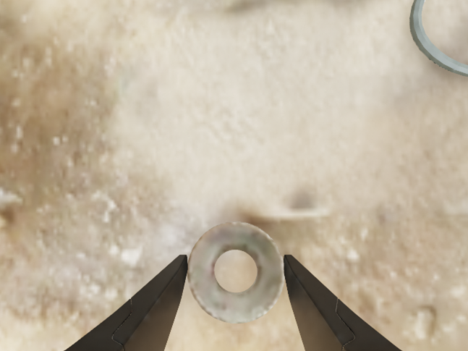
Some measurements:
jaw tips to the grinder power cord located at column 422, row 42 forward along the approach axis: 4.0 centimetres.
finger alignment to the grinder power cord located at column 422, row 42: 11.9 centimetres right, then 12.8 centimetres up.
